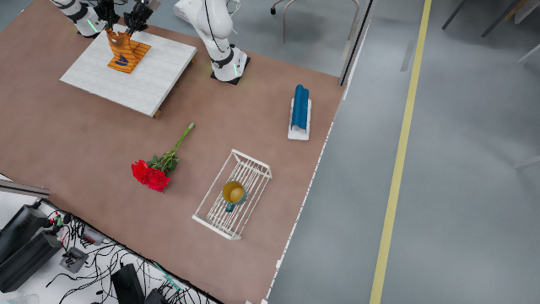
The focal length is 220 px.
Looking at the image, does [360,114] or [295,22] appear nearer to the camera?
[360,114]

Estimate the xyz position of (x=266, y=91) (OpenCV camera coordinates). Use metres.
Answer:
(-0.021, -0.332, 1.217)

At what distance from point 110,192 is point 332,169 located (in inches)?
57.45

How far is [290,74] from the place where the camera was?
1244 millimetres

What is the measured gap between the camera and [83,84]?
1.231 meters

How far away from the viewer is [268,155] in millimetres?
1083

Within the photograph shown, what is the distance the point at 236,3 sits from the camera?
8.303 feet

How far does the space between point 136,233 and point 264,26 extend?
2264 millimetres

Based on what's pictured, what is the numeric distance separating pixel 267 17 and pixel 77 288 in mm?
2653

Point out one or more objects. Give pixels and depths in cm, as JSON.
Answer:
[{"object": "power brick", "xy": [126, 293], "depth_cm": 88.9}, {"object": "power supply", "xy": [12, 274], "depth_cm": 92.4}, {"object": "towel", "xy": [297, 116], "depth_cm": 100.3}, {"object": "red flowers", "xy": [157, 180], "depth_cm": 94.8}, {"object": "white board", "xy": [157, 74], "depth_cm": 121.4}, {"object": "white rack", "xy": [236, 237], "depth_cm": 87.2}]

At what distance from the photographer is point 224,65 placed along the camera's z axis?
3.753 ft

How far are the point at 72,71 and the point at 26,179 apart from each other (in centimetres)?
63.0

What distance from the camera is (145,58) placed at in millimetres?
1263

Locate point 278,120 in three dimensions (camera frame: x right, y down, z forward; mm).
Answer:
(46, -164, 1148)

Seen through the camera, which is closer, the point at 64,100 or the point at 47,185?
the point at 47,185

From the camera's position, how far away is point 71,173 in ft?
3.709

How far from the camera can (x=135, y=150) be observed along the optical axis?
114.9 cm

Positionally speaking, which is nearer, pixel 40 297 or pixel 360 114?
pixel 40 297
